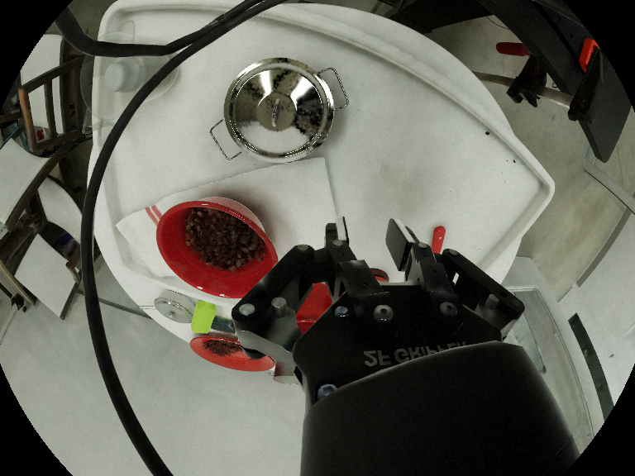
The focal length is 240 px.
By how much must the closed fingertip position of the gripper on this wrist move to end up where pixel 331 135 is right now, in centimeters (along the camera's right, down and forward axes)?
(-2.1, -10.2, 6.2)

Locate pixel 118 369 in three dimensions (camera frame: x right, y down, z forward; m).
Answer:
(-0.851, 0.565, 0.636)

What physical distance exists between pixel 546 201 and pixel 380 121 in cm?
29.5

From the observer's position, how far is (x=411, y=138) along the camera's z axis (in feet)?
0.751

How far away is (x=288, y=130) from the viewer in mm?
190

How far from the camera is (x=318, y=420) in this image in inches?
1.71

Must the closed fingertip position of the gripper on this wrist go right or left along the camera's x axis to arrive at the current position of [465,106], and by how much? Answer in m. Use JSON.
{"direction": "right", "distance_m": 0.115}

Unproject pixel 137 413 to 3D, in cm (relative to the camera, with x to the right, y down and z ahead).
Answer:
(-69.3, 67.7, 53.2)

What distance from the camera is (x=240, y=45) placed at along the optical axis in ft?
0.544

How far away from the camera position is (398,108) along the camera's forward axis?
0.209m

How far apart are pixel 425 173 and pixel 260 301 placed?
0.818 ft

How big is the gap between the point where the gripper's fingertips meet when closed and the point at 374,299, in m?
0.098

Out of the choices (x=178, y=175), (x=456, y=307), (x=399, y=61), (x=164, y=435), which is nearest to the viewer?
(x=456, y=307)

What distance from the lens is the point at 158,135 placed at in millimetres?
221

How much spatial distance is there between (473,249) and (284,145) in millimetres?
336

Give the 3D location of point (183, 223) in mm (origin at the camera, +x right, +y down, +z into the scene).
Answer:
(-182, -20, 285)

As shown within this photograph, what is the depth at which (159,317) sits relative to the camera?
521 millimetres

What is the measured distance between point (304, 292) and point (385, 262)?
25.8 centimetres

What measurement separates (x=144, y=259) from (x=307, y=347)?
395 mm

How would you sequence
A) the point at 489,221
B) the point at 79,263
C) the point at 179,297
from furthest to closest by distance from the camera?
the point at 79,263 → the point at 179,297 → the point at 489,221

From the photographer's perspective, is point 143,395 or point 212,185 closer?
point 212,185

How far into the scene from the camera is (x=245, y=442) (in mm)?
572

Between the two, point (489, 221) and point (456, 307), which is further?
point (489, 221)

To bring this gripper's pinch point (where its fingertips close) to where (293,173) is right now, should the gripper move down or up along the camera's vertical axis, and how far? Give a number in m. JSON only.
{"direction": "up", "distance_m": 0.066}

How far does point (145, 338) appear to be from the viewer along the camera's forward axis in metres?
0.789

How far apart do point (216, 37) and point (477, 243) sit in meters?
0.413

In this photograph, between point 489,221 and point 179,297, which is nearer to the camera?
point 489,221
